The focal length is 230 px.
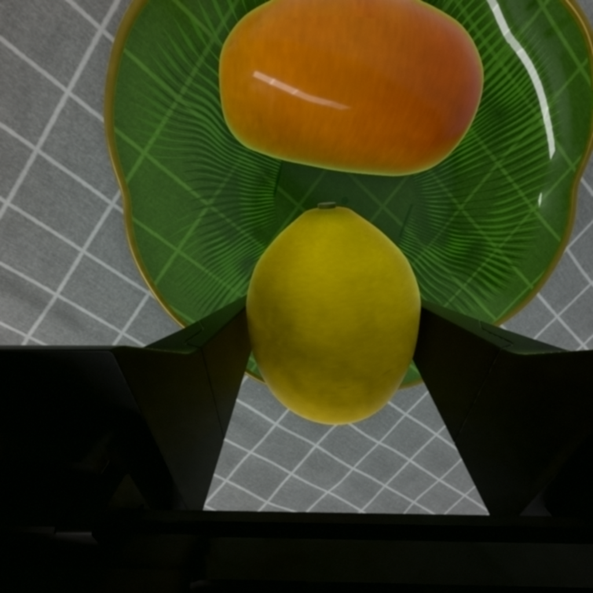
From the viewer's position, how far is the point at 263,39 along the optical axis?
0.268 feet

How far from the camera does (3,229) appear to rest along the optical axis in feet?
0.482

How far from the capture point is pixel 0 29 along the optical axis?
0.404 feet

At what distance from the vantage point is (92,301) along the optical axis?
0.164m

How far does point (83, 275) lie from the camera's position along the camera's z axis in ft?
0.522

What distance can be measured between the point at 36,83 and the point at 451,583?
242 mm

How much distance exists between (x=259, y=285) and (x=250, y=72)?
8.1 centimetres

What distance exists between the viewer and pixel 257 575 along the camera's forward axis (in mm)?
23

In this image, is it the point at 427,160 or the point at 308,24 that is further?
the point at 427,160

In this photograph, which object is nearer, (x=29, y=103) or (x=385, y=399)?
(x=385, y=399)

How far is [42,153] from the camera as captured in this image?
0.139 m

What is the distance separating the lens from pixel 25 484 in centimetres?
3.6

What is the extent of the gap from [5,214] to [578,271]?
417mm

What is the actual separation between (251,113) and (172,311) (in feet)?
0.331

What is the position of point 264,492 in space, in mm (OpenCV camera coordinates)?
(-30, 184, 220)

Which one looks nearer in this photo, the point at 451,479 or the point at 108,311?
the point at 108,311

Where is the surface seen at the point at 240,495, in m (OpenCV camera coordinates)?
(-0.053, 0.186, 0.219)

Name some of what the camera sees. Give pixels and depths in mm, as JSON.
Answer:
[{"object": "orange mango", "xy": [362, 99], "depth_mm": 87}, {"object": "yellow lemon", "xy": [366, 290], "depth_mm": 62}]
